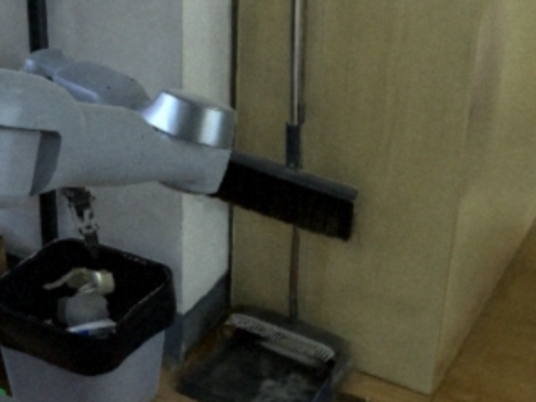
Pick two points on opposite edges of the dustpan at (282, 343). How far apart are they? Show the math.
Physical size ≈ 25.1 cm
Edges: (232, 306), (342, 388)
Size in pixels = √((342 - 232)² + (388 - 306)²) = 137 px
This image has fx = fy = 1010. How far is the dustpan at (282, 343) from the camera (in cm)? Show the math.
Depth = focal length × physical size / size in pixels = 1010 × 25.1 / 137 = 185.0 cm
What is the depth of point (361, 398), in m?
1.753
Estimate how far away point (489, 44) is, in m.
1.545
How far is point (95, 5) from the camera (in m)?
1.620
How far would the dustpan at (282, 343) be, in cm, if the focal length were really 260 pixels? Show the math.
Depth = focal length × physical size / size in pixels = 260 × 25.1 / 137 = 47.6 cm
